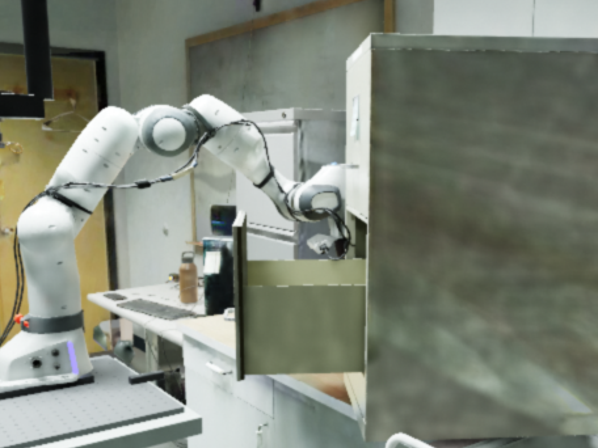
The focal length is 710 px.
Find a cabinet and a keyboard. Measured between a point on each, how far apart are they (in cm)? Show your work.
Cabinet: pixel (597, 220), depth ≈ 134.8 cm
Keyboard: pixel (155, 311), depth ≈ 322.3 cm
Gap in the image plane ≈ 133.1 cm
Depth gap = 322.3 − 134.8 = 187.5 cm
Distance = √(gap in the image plane² + depth gap²) = √(133.1² + 187.5²) = 229.9 cm
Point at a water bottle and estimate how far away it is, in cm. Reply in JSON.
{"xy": [188, 278], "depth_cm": 340.2}
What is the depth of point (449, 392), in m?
1.39
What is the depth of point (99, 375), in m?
1.64
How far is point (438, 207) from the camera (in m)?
1.32
